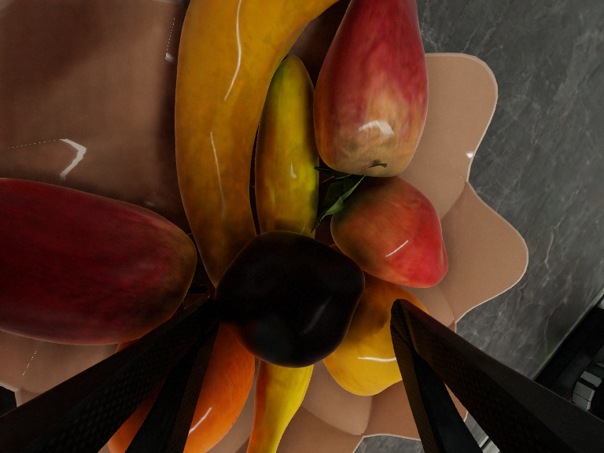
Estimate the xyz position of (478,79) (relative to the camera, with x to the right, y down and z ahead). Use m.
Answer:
(0.083, -0.070, 0.096)

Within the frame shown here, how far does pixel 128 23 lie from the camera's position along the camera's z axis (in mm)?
74

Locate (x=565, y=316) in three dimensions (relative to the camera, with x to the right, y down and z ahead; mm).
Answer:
(313, 107, 241)

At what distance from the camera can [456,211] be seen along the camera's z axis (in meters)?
0.125

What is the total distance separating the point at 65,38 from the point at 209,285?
0.118 metres

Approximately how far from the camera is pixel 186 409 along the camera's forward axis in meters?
0.067

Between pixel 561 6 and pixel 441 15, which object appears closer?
pixel 441 15

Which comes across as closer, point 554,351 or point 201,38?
point 201,38

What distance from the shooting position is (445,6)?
0.164m

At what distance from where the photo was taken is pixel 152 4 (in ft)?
0.246

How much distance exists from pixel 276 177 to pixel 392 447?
272 mm

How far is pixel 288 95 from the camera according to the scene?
3.67 inches

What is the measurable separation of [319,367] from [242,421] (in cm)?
5.3

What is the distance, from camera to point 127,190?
0.100 meters

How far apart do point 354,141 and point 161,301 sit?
0.095 metres

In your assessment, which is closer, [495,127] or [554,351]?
[495,127]

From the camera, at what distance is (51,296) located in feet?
0.182
